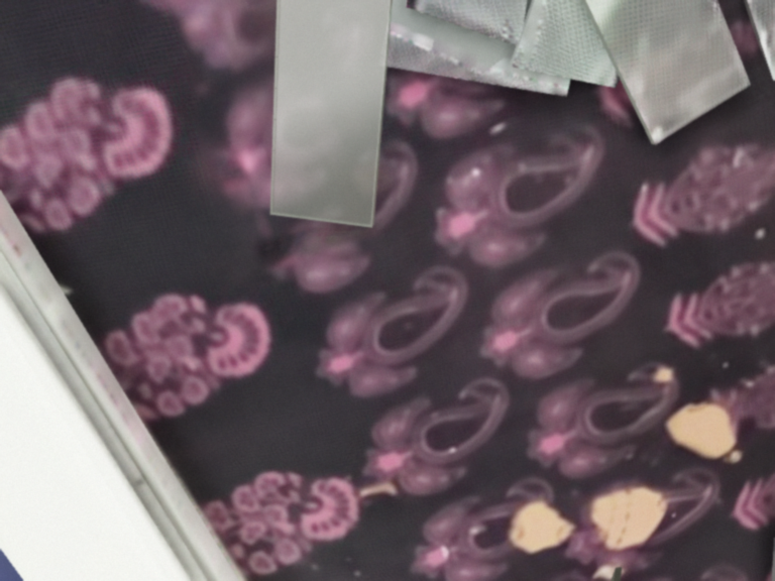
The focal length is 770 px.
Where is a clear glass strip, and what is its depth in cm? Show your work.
Pixel: (344, 35)
Edge pixels: (273, 109), (383, 114)
Span in the image = √((383 − 273)² + (114 − 109)²) = 110 px
Actual span ≈ 2.7 cm
Depth = focal length × actual span / span in the image = 770 × 2.7 / 110 = 18.9 cm
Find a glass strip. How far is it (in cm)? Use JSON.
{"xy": [544, 32], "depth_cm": 17.7}
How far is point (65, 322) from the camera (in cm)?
20.9
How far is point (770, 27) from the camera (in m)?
0.184
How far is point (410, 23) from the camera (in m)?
0.181
